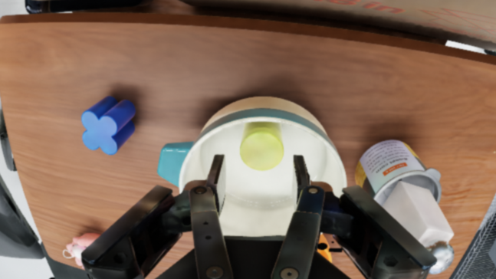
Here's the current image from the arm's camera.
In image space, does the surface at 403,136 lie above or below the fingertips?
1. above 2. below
1
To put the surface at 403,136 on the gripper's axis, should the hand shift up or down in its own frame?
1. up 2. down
2
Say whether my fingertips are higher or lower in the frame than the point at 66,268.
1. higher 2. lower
1
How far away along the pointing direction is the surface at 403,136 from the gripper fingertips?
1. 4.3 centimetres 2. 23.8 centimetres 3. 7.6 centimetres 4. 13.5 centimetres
3
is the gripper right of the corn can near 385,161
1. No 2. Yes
1
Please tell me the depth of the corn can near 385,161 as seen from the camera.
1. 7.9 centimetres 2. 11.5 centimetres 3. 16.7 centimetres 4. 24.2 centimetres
4
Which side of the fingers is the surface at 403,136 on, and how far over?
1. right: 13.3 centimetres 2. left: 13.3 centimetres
1
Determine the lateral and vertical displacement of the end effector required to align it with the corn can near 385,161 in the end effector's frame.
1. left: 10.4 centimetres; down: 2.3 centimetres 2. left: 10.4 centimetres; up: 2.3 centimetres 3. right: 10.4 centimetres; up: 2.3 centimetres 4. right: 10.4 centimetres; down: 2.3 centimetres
4
